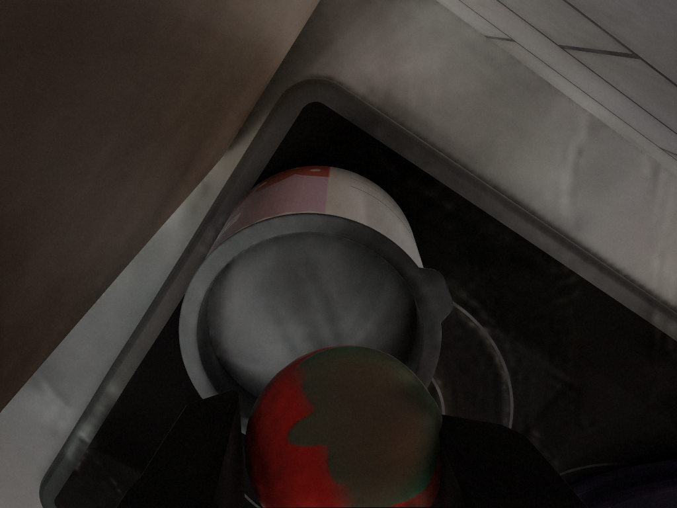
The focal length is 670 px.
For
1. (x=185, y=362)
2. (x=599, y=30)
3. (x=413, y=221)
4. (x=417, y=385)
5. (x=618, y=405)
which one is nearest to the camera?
(x=599, y=30)

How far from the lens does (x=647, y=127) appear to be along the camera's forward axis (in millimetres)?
154

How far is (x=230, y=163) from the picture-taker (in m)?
0.21

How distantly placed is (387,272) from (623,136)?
0.09m

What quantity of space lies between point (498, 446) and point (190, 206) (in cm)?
13.0

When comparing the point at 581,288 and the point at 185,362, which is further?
the point at 581,288

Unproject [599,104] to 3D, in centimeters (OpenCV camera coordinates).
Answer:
(6.7, -3.8, 17.2)

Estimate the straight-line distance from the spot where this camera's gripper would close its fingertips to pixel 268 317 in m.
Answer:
0.04

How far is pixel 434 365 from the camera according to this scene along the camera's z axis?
0.17m

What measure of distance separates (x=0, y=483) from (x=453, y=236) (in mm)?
191

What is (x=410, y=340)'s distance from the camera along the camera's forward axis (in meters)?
0.18

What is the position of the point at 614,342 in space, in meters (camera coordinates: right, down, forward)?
(0.093, 0.030, 0.225)

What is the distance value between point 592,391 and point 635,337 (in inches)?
0.94

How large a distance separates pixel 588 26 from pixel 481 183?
112mm

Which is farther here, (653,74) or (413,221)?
(413,221)

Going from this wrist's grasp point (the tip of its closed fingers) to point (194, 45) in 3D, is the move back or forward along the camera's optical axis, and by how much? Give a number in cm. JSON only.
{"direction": "back", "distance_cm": 8.3}

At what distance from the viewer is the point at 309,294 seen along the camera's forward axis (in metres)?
0.17

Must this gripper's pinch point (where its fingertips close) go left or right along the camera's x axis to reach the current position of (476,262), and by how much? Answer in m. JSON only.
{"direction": "right", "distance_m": 0.044}

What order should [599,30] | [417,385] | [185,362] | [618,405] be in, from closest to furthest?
[599,30]
[417,385]
[185,362]
[618,405]

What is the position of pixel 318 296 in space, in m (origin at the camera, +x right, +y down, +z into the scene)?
(-0.005, 0.011, 0.172)

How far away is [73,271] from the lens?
2.55 inches

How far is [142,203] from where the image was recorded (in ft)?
0.28

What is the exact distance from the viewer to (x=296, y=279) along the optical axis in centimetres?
17.0

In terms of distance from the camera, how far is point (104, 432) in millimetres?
239

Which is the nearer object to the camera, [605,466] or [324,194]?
[324,194]

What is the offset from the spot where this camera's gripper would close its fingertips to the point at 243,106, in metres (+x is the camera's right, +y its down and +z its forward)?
(-0.022, -0.073, 0.018)

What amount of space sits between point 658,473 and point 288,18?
20.6 centimetres
